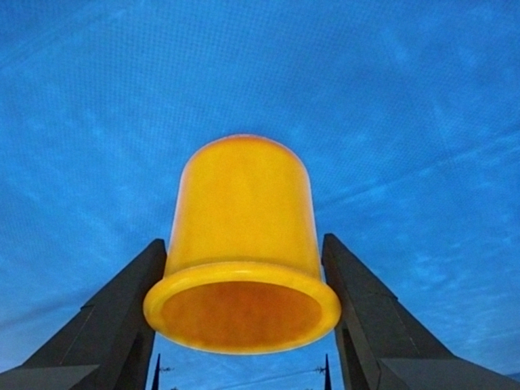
Operator: how long is the yellow cup
Give it in inches. Round it. Use a full sentence.
Robot: End to end, the yellow cup spans about 3 inches.
Operator: how wide is the yellow cup, more than 0.9 inches?
Robot: yep
Operator: Give the depth of the yellow cup relative to the camera. Give it in inches. Round it. Use a full sentence.
Robot: The depth of the yellow cup is 6 inches.
